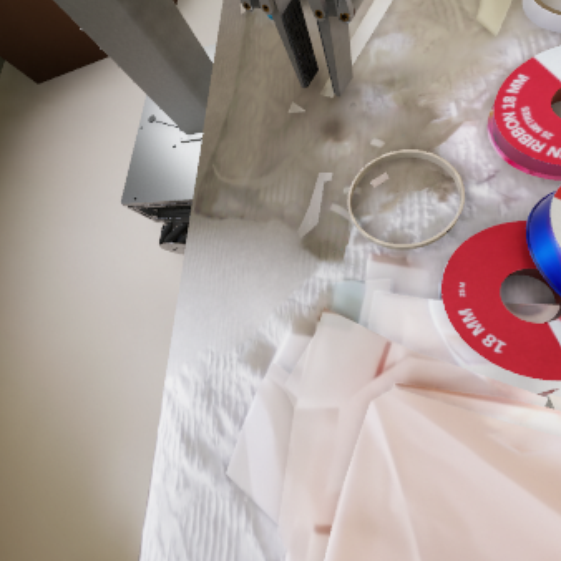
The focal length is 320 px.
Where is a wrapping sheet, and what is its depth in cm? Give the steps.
Location: (273, 420)
Opposite edges: (237, 438), (288, 445)
Size in the image = √((288 - 237)² + (445 - 438)²) = 51 px
True size ≈ 3.9 cm
Distance from the camera = focal length · true size / size in the image = 320 · 3.9 / 51 = 24.5 cm
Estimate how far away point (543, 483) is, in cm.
15.7
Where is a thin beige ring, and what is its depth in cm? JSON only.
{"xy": [458, 180], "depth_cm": 22.6}
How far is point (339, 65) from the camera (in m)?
0.252
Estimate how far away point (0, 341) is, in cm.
154.9
